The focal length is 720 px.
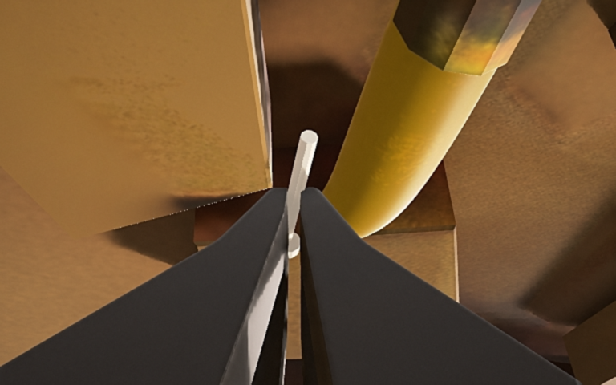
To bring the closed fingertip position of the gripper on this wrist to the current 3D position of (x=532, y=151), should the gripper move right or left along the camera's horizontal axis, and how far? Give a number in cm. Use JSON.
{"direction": "right", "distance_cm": 8.8}

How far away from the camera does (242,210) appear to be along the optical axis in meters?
0.249

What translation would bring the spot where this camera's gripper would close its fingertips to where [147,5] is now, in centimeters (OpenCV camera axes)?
(-3.4, -4.7, 3.5)

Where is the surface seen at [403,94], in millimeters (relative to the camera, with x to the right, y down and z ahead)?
(22, -23, 169)

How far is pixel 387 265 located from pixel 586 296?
1.076ft

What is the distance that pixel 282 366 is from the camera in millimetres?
114

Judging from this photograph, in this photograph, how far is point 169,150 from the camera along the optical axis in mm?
204

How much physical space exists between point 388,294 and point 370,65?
0.170 metres

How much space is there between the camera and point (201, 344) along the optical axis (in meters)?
0.060

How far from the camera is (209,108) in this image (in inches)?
7.52

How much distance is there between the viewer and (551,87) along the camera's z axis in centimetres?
24.5

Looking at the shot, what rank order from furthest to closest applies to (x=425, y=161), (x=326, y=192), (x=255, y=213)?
(x=326, y=192) > (x=425, y=161) > (x=255, y=213)

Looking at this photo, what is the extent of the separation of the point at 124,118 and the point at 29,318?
215 millimetres

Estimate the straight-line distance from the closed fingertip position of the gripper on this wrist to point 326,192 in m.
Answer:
0.086

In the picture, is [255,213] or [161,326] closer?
[161,326]

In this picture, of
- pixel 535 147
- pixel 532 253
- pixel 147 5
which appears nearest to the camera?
pixel 147 5

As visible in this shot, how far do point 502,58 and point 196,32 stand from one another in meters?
0.071

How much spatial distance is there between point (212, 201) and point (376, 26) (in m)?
0.074

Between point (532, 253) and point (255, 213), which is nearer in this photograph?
point (255, 213)

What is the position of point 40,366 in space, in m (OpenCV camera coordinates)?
(-0.021, 0.014, 0.056)

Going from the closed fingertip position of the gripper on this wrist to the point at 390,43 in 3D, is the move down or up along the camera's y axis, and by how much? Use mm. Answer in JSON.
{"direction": "up", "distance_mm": 39}

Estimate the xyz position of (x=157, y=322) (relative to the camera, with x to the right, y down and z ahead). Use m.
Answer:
(-0.014, 0.012, 0.065)

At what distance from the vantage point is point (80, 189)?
0.217m

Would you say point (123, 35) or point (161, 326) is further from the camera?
point (123, 35)

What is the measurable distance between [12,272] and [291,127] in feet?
0.525

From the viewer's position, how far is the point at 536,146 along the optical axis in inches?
10.68

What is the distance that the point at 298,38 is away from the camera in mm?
223
